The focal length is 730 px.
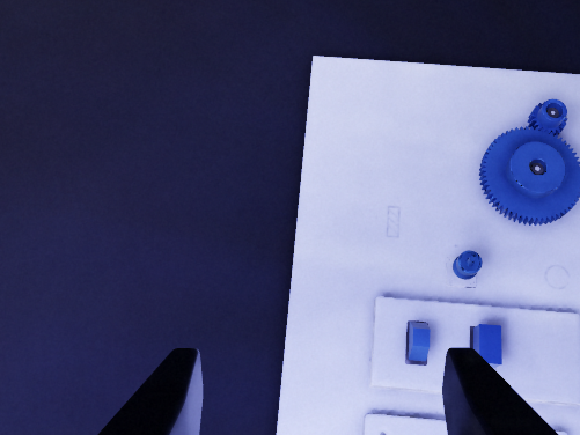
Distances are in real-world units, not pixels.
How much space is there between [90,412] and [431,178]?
0.805ft

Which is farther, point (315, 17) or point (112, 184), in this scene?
point (315, 17)

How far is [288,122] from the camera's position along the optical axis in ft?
1.558

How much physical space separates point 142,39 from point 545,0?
0.925ft

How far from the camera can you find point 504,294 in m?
0.430

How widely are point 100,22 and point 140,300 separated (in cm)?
20.0

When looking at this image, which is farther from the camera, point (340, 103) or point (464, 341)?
point (340, 103)

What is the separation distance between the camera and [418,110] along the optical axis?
467mm

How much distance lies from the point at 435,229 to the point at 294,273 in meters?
0.090

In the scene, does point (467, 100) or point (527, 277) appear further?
point (467, 100)

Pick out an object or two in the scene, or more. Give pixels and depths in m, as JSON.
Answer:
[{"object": "small blue block", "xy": [423, 349], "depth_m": 0.401}, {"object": "small blue gear", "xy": [535, 119], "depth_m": 0.451}]

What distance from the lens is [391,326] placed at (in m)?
0.419

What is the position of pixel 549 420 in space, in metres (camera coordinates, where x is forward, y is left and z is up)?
(0.409, -0.144, -0.113)

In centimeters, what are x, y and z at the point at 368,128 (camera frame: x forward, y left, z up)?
(46.5, -5.1, 5.7)

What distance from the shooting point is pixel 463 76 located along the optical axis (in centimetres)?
47.4

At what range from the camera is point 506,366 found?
410 mm

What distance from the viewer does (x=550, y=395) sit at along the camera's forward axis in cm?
40.5

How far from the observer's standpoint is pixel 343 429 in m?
0.411
